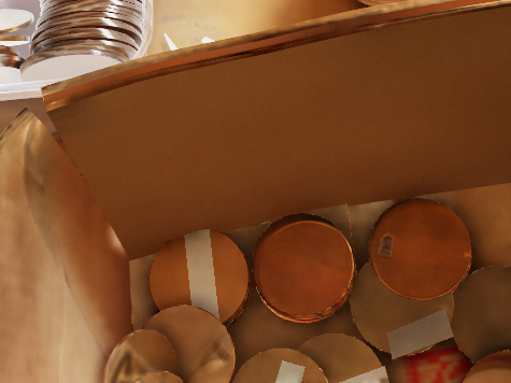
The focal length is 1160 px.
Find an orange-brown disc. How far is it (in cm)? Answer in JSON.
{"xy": [413, 255], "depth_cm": 57.1}
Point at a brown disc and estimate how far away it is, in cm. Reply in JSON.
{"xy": [352, 368], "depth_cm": 55.9}
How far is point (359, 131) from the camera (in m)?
0.52
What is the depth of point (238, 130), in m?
0.50
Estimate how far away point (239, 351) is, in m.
0.57
